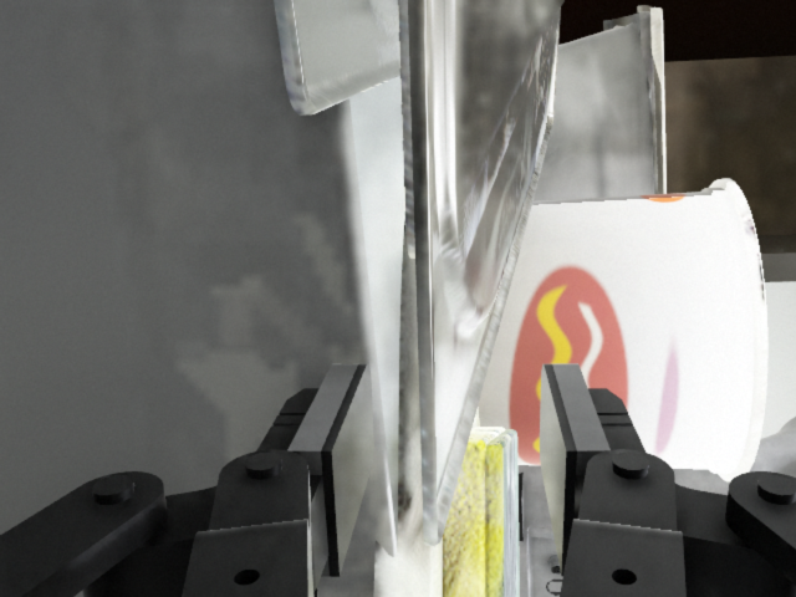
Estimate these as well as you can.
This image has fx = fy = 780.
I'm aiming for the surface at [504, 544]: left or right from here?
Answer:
Right
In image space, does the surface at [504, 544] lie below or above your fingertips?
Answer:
Below
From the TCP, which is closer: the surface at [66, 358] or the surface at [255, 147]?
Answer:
The surface at [255, 147]
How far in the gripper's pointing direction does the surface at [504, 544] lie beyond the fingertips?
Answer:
Roughly 0.070m
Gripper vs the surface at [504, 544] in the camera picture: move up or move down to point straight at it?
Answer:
Down
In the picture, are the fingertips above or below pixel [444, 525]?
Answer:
Above
